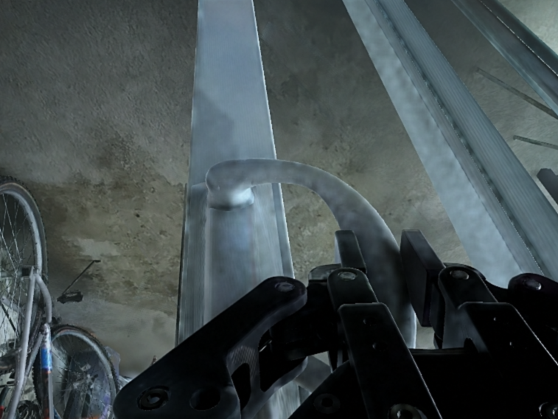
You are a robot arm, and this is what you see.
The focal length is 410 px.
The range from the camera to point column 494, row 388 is 8 cm.
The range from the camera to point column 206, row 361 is 9 cm.
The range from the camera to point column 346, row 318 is 9 cm.
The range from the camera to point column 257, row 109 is 31 cm.
